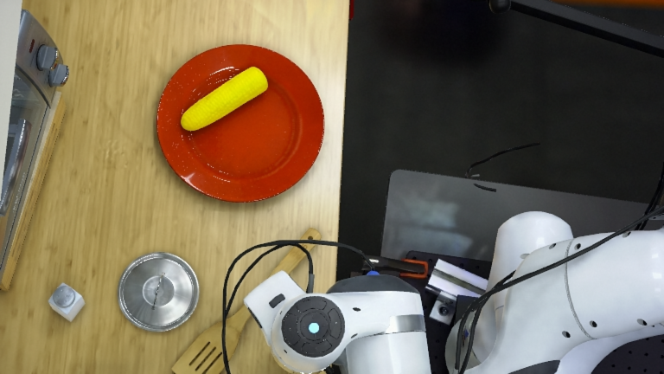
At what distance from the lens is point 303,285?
6.468 ft

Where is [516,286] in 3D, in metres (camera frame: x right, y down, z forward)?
(0.197, 0.105, 1.391)

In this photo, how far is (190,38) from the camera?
6.809ft

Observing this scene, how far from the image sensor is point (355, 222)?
2866mm

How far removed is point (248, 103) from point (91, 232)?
315mm

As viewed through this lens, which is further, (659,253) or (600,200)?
(600,200)

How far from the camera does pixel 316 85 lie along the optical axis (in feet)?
6.785

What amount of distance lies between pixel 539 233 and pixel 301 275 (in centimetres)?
45.3

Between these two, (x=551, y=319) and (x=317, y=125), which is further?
(x=317, y=125)

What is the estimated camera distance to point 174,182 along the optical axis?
200.4cm

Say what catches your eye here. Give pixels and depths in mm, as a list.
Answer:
- yellow corn [253, 81]: 2014 mm
- salt shaker [63, 302]: 1868 mm
- silver pot lid [173, 291]: 1944 mm

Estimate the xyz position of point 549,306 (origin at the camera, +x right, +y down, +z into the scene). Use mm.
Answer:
(227, 125, 1363)

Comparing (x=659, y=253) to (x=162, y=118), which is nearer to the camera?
(x=659, y=253)

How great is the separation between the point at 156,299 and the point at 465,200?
1.740 ft

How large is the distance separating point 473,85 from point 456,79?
0.131 feet

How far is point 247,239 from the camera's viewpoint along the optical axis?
1.986 m

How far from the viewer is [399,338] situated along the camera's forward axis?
148.5 centimetres

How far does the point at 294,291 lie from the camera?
1.602m
